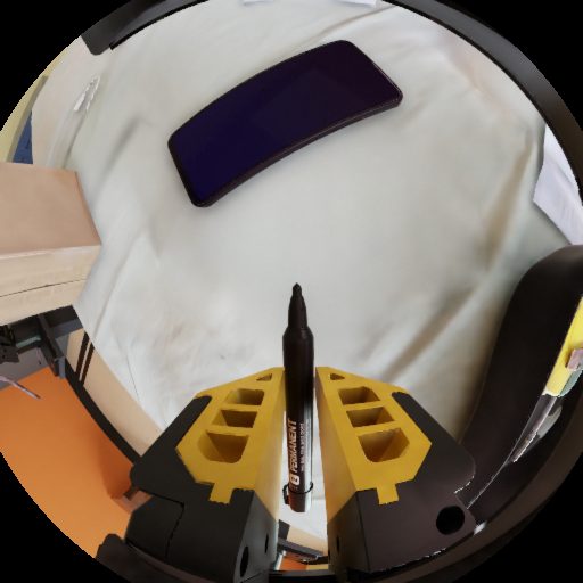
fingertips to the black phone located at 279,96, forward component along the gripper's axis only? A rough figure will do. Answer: 10 cm
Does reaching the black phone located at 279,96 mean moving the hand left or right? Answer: Left
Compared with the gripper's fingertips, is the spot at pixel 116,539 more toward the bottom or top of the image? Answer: Bottom
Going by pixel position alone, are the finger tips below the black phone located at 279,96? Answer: Yes
